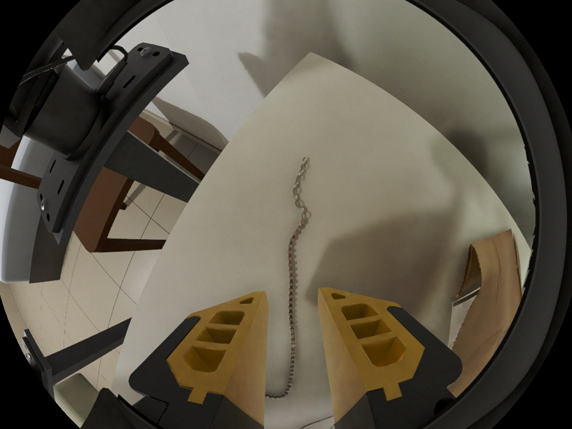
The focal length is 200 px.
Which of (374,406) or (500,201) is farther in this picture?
(500,201)

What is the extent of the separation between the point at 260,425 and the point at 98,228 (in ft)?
2.005

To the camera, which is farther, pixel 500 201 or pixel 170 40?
pixel 170 40

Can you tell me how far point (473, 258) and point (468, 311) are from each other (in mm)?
48

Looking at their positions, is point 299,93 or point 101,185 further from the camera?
point 101,185

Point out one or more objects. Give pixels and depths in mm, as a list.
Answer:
- beaded bracelet (290, 307): 118 mm

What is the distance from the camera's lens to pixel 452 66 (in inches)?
3.67

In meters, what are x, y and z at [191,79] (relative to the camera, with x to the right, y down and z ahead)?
(-0.208, -0.297, 0.348)

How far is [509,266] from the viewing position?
0.114 meters

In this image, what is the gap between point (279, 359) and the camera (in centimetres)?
11.5

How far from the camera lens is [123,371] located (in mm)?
106

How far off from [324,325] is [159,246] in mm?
888

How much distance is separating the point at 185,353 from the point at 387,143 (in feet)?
0.548

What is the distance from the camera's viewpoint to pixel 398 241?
127 millimetres

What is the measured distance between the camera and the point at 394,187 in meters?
0.131

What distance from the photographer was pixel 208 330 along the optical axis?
0.058 m

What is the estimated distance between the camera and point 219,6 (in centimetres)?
14.1

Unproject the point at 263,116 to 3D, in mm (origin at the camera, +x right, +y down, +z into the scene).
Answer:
(-16, -70, 135)
